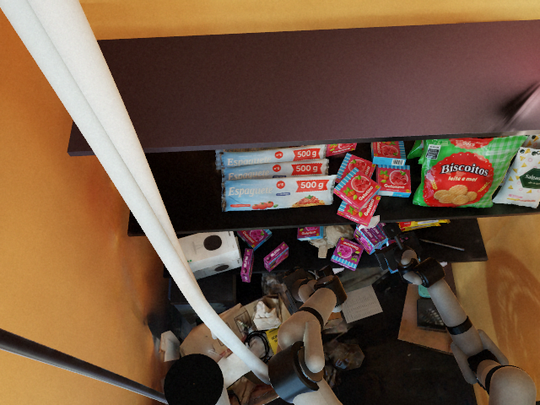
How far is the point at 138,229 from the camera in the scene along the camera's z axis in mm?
1202

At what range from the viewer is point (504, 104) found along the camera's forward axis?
0.890 meters

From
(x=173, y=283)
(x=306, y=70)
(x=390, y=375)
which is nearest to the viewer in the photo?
(x=306, y=70)

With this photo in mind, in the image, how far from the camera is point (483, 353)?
1.160 metres

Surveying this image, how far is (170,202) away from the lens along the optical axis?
1.239 metres

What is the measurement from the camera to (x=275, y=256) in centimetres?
147.3

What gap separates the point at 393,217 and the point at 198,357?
786mm

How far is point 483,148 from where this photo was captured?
108.2 centimetres

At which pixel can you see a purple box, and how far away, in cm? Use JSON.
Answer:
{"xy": [279, 251], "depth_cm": 148.2}

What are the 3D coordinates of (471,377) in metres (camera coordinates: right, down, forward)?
(0.517, 0.449, 1.158)

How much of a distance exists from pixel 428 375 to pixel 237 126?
1.360 m

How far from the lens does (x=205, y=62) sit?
95.5 centimetres

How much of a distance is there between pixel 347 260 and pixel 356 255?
3.7 cm

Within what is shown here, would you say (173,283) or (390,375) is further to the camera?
(390,375)

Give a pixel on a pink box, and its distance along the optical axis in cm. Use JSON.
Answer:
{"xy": [351, 213], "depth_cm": 118.6}

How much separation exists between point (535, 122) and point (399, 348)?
46.08 inches

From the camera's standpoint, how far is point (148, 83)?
932mm

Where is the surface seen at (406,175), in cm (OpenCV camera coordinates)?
(37.3, -7.3, 123.6)

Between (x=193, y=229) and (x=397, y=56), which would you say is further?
(x=193, y=229)
